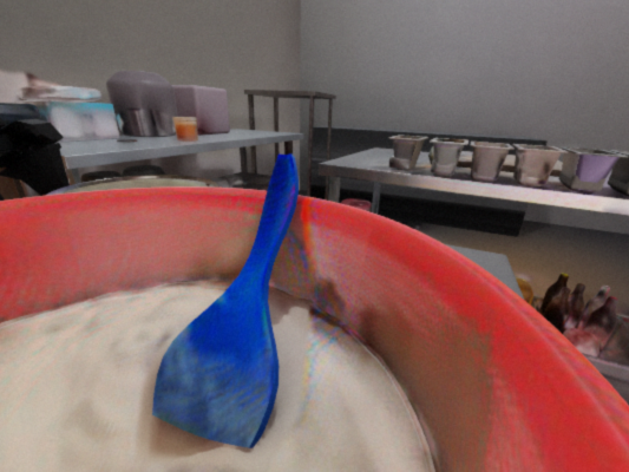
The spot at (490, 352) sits 9.9 centimetres from the camera.
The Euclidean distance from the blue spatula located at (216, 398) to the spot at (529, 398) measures 13.0 centimetres.
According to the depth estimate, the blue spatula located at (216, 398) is 14.6 centimetres from the camera.
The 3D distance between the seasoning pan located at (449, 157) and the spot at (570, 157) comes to 31.3 centimetres.
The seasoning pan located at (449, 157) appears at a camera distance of 86.9 centimetres.
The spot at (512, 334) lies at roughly 9.3 centimetres from the camera.
